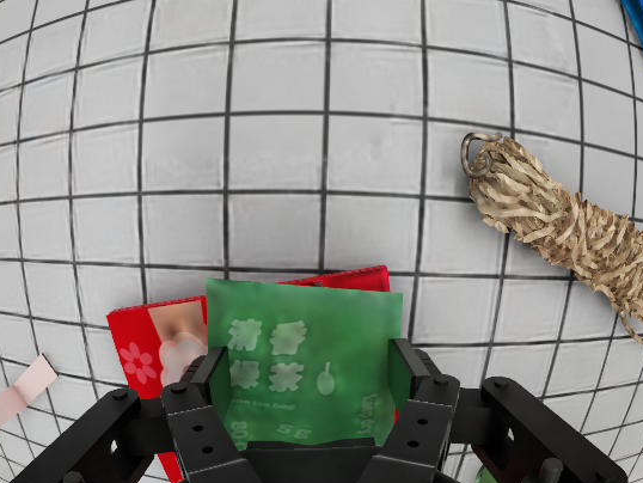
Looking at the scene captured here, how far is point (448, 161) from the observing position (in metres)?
0.169

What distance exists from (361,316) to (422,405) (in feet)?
0.213

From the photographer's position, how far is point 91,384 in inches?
7.52

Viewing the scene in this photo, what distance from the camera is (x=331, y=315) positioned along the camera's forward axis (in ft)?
0.475

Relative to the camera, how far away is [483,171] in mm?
143

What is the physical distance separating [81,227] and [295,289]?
0.427 feet

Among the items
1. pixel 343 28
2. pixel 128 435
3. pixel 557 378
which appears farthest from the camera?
pixel 557 378

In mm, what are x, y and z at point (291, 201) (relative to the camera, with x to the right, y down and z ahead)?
(-14, -19, 173)

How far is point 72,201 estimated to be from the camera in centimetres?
17.5

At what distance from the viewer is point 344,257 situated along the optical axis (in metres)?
0.177

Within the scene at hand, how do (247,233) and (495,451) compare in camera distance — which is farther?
(247,233)

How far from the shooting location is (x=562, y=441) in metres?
0.066

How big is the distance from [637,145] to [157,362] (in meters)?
0.305

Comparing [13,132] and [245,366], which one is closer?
[245,366]

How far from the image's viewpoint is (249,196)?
173mm

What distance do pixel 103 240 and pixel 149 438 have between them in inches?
4.85

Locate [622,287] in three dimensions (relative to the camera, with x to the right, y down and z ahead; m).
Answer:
(0.157, 0.021, 0.149)

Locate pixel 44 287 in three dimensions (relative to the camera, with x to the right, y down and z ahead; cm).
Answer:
(-16.9, 2.5, 18.2)

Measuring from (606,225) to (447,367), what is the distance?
0.368ft

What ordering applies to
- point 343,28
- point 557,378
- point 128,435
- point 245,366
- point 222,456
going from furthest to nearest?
point 557,378, point 343,28, point 245,366, point 128,435, point 222,456

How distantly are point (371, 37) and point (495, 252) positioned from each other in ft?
0.403

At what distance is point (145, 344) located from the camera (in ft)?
0.572
